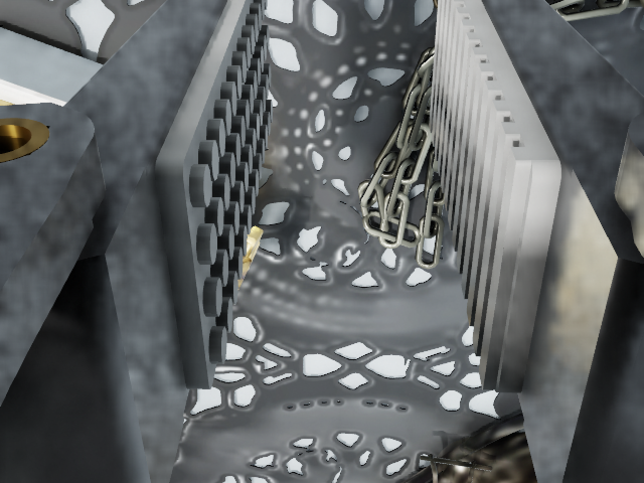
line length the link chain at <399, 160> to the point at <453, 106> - 4 inches.
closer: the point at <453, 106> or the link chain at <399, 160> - The point at <453, 106>.
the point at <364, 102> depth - 7 inches.
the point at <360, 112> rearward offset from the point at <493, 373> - 4 inches.
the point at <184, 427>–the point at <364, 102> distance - 4 inches.
